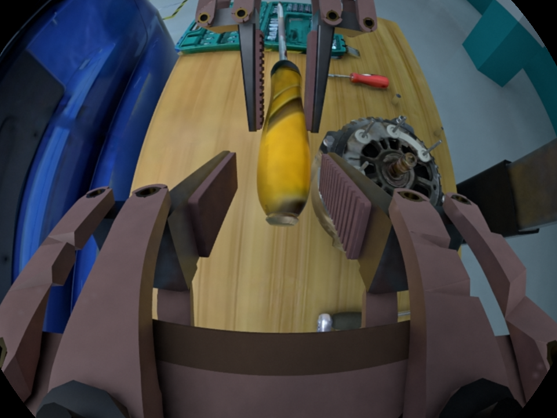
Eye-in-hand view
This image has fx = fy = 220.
| front-most of the spot at pixel x=485, y=282, the yellow handled screwdriver @ x=287, y=165 | The yellow handled screwdriver @ x=287, y=165. |
| less depth (the spot at pixel x=181, y=53 vs the spot at pixel x=348, y=194) | The spot at pixel x=348, y=194. |
| the red handled screwdriver @ x=377, y=81 range from camera | 34.7 centimetres. |
| farther from lens, the spot at pixel x=358, y=181 or the spot at pixel x=286, y=5 | The spot at pixel x=286, y=5. |
| est. distance the spot at pixel x=450, y=323 to the spot at pixel x=348, y=194 | 5.2 centimetres. |
